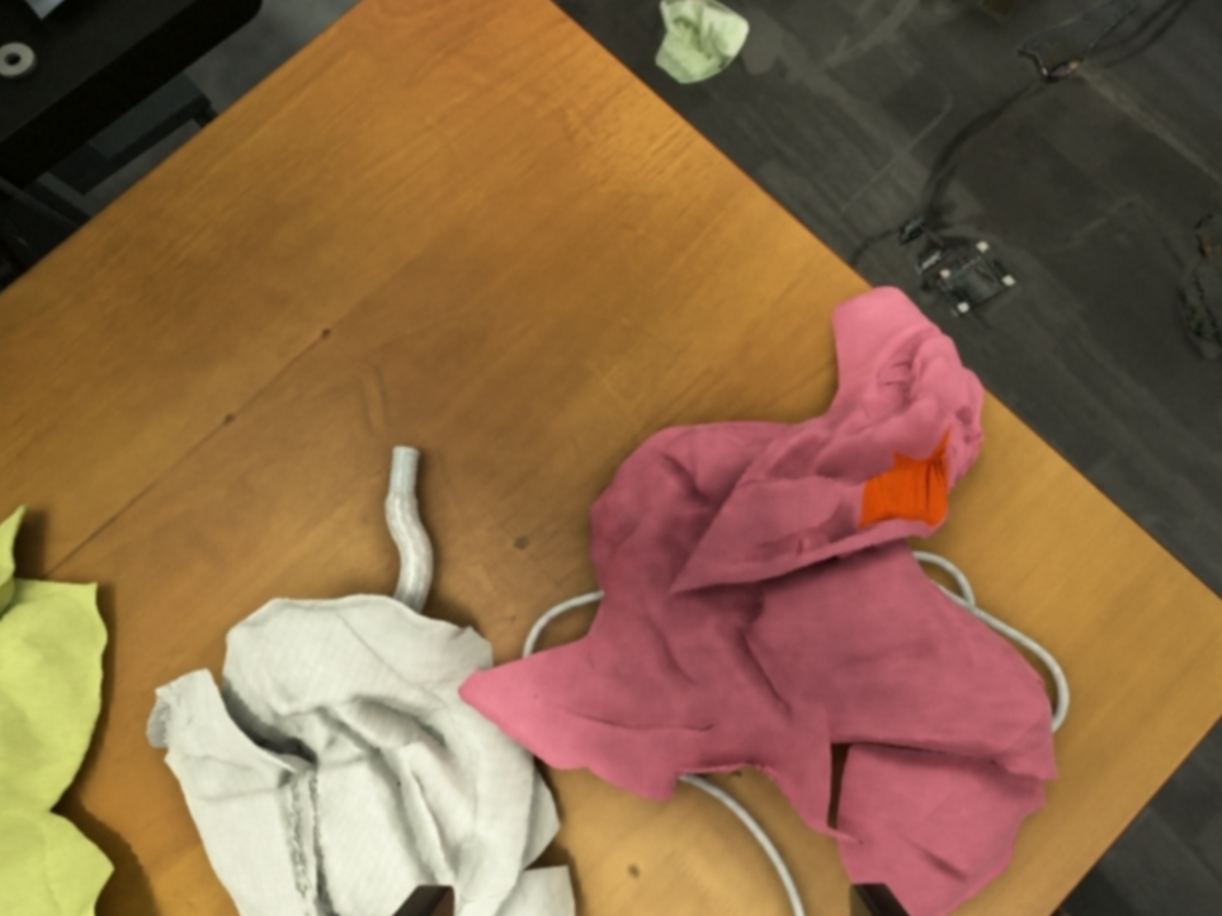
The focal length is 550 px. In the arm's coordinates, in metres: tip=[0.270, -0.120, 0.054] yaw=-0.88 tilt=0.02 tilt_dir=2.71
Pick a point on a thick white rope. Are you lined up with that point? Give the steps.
Thick white rope: at (402, 495)
Spot straight below the gripper: (659, 763)
Error right in the picture: about -0.124 m
Error up in the picture: about 0.119 m
Picture right, in the arm's axes = (cos(yaw), sin(yaw)) = (cos(-0.88), sin(-0.88)) = (0.637, -0.771)
Picture up, in the arm's axes = (-sin(yaw), cos(yaw)) = (0.771, 0.637)
Move = error right * picture right + error up * picture up = -0.124 * (0.637, -0.771) + 0.119 * (0.771, 0.637) = (0.013, 0.171) m
Goal = tip + move = (0.270, -0.120) + (0.013, 0.171) = (0.283, 0.051) m
Length of the move = sqrt(0.013^2 + 0.171^2) = 0.171 m
Lined up (within 0.02 m)? 0.171 >= 0.02, so no
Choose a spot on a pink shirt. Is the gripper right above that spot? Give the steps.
Pink shirt: at (756, 609)
Spot straight below the gripper: (659, 763)
Error right in the picture: about 0.042 m
Error up in the picture: about 0.065 m
Picture right, in the arm's axes = (cos(yaw), sin(yaw)) = (cos(-0.88), sin(-0.88)) = (0.637, -0.771)
Picture up, in the arm's axes = (-sin(yaw), cos(yaw)) = (0.771, 0.637)
Move = error right * picture right + error up * picture up = 0.042 * (0.637, -0.771) + 0.065 * (0.771, 0.637) = (0.077, 0.009) m
Goal = tip + move = (0.270, -0.120) + (0.077, 0.009) = (0.347, -0.111) m
Length of the move = sqrt(0.077^2 + 0.009^2) = 0.078 m
Lined up (within 0.02 m)? 0.078 >= 0.02, so no
